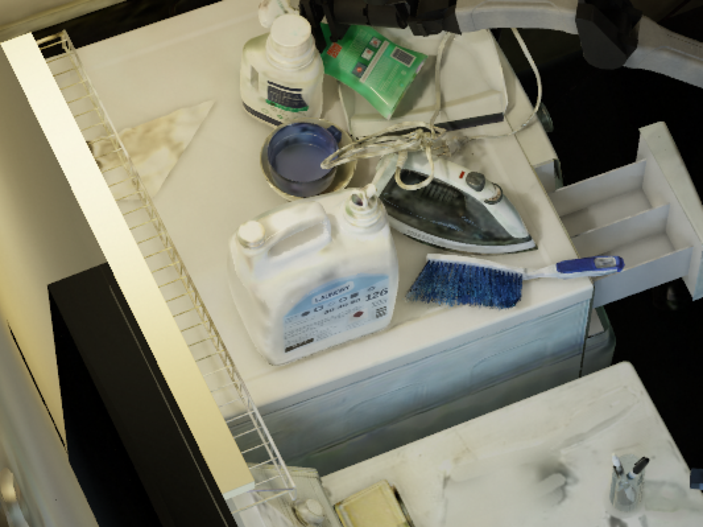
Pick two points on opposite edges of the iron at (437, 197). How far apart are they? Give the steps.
Physical size ≈ 26.9 cm
Edge pixels: (365, 137), (505, 254)
Size in the image = √((505 − 365)² + (254 − 137)²) = 182 px
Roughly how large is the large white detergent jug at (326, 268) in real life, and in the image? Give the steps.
Physical size ≈ 24.9 cm
Edge pixels: (235, 302), (394, 244)
Size in the image = √((394 − 235)² + (302 − 244)²) = 169 px
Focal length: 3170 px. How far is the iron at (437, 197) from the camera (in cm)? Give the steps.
Distance from the camera = focal length × physical size ÷ size in the image = 3170 × 26.9 ÷ 182 = 468.5 cm
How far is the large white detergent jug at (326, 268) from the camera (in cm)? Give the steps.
Distance from the camera = focal length × physical size ÷ size in the image = 3170 × 24.9 ÷ 169 = 467.1 cm
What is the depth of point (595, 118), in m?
6.000
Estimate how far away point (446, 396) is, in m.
4.738
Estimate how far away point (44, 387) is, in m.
3.629
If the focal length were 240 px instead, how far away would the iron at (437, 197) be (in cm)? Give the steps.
Distance from the camera = focal length × physical size ÷ size in the image = 240 × 26.9 ÷ 182 = 35.5 cm
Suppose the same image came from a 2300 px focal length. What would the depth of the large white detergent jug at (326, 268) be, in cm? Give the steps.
Distance from the camera = focal length × physical size ÷ size in the image = 2300 × 24.9 ÷ 169 = 338.9 cm
